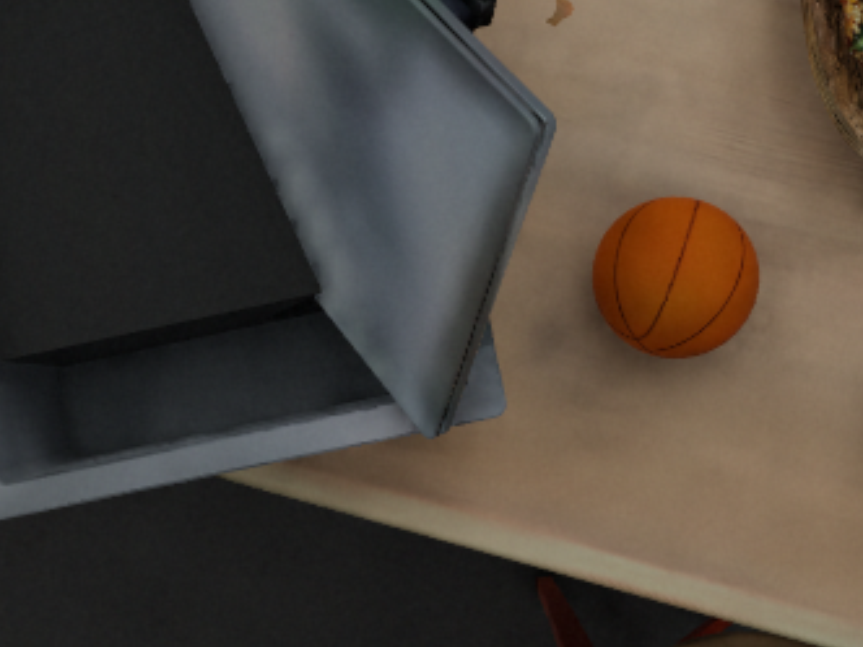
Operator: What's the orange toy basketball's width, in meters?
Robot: 0.087 m.
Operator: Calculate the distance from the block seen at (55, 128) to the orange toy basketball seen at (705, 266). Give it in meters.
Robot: 0.343 m.
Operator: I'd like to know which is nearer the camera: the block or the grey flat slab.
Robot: The grey flat slab.
